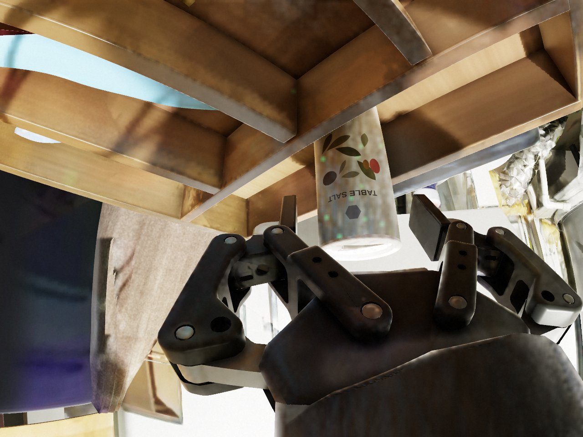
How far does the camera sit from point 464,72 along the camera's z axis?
135 mm

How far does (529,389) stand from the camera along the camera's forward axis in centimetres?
2.9

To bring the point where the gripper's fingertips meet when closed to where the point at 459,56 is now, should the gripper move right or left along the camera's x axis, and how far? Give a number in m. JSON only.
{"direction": "right", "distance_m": 0.026}

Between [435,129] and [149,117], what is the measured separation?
16.9 cm

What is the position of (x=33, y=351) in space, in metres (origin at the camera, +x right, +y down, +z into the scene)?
(-0.581, 0.300, 0.450)

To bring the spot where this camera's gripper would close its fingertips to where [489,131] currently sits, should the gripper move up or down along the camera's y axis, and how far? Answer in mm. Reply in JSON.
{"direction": "up", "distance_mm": 38}

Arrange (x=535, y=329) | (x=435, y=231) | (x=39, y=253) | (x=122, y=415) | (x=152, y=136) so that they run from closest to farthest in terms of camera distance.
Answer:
(x=535, y=329)
(x=435, y=231)
(x=152, y=136)
(x=39, y=253)
(x=122, y=415)

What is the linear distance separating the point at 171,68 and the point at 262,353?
10.1cm

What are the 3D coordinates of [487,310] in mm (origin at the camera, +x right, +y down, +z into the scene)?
(61, 28, 76)

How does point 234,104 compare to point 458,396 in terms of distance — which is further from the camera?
point 234,104

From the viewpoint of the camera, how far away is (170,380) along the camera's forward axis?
1023 mm

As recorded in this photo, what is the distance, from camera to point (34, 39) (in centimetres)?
7.7

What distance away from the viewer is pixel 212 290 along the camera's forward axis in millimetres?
88

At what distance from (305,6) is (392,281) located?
118 millimetres

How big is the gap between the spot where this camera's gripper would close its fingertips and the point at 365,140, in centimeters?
4.0

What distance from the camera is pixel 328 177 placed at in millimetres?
144

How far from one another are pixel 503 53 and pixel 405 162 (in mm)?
90

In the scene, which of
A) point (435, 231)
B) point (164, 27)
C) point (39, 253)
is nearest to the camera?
point (164, 27)

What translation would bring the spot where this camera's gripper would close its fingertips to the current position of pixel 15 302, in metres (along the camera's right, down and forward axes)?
(-0.624, 0.187, 0.256)

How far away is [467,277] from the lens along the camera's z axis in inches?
3.19

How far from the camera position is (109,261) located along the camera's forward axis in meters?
0.687

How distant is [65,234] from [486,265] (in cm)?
83.3

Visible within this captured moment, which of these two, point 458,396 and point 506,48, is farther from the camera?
point 506,48

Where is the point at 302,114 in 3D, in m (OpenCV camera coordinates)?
(0.005, -0.050, 0.139)

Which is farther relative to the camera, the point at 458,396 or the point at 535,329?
the point at 535,329

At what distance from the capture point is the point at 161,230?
0.789 meters

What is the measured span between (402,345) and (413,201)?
106 mm
